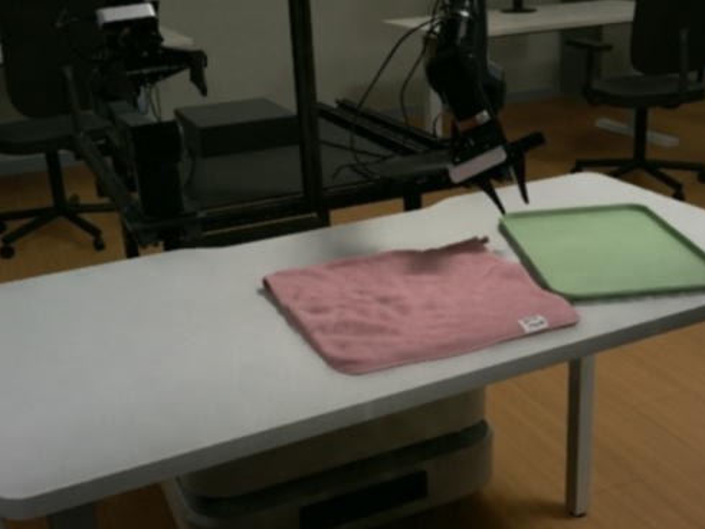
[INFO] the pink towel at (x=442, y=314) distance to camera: 1.2 m
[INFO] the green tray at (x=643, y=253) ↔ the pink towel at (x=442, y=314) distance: 0.4 m
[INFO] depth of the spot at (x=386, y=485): 1.9 m
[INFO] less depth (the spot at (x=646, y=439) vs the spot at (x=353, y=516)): the spot at (x=353, y=516)
